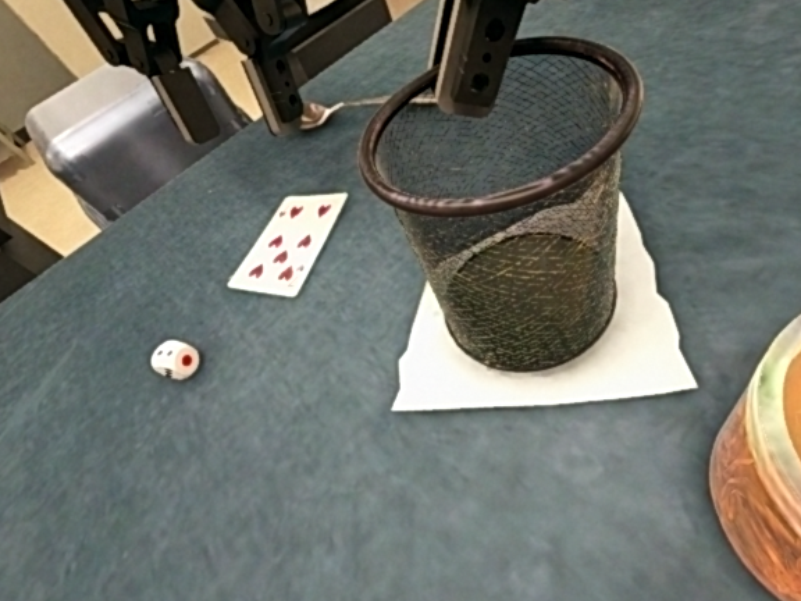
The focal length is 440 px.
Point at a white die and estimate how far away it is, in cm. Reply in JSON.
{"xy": [182, 355], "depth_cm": 24.7}
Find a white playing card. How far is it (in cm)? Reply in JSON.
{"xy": [302, 242], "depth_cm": 29.4}
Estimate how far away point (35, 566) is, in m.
0.210
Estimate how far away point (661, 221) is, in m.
0.226
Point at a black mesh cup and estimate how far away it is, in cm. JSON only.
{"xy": [547, 281], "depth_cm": 14.4}
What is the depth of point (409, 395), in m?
0.204
